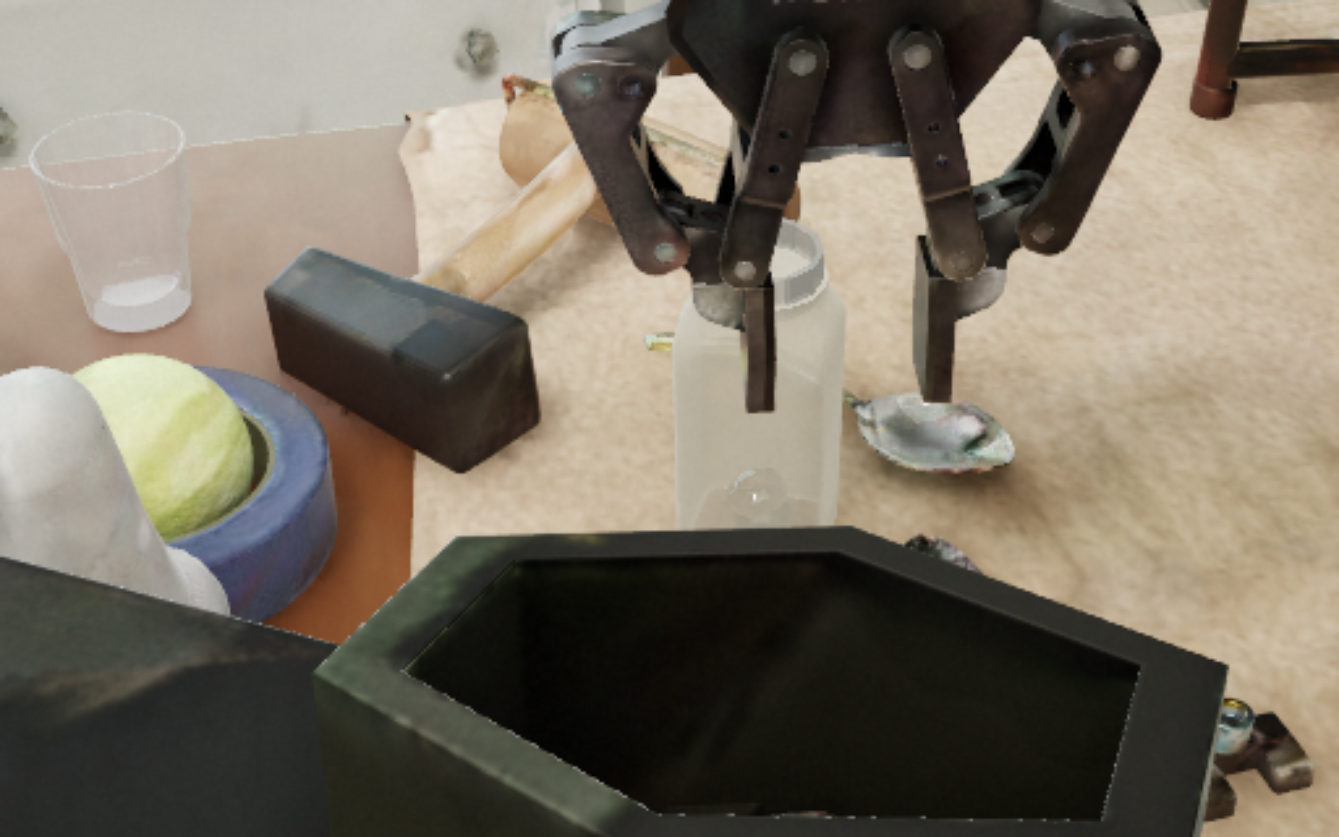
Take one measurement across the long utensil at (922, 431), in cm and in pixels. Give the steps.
Physical size ~ 4.9 cm
Edge pixels: (857, 423), (1012, 444)
Size in the image = sqrt((1012 - 857)**2 + (444 - 423)**2) = 156 px
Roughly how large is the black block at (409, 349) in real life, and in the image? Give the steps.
Physical size ~ 10.3 cm
Edge pixels: (277, 274), (538, 423)
Size in the image = sqrt((538 - 277)**2 + (423 - 274)**2) = 301 px
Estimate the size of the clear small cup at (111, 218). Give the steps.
Physical size ~ 7.5 cm
Edge pixels: (105, 112), (119, 331)
Size in the image = sqrt((119 - 105)**2 + (331 - 112)**2) = 219 px
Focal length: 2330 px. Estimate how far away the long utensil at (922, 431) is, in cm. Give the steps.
Distance from the camera = focal length * physical size / size in the image = 2330 * 4.9 / 156 = 73.2 cm
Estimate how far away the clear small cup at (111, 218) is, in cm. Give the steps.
Distance from the camera = focal length * physical size / size in the image = 2330 * 7.5 / 219 = 79.8 cm
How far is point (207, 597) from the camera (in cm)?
62.5
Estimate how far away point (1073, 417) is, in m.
0.755
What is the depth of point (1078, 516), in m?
0.714
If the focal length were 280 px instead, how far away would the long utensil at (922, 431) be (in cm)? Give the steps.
Distance from the camera = focal length * physical size / size in the image = 280 * 4.9 / 156 = 8.8 cm
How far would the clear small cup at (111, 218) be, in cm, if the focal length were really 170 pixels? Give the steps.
Distance from the camera = focal length * physical size / size in the image = 170 * 7.5 / 219 = 5.8 cm
